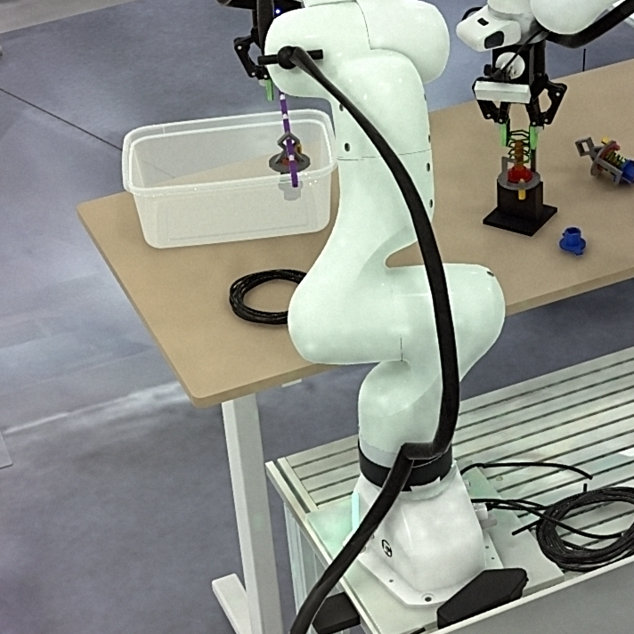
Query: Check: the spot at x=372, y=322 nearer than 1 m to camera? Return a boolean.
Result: False
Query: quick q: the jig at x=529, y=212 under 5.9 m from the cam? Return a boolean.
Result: True
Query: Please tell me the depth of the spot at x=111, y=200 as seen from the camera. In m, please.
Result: 2.69
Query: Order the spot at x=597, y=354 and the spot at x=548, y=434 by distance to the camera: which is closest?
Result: spot at x=548, y=434
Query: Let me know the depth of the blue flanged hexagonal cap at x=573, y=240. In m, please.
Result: 2.45
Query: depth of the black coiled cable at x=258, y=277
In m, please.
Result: 2.45
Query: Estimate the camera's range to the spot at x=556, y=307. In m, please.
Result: 3.89
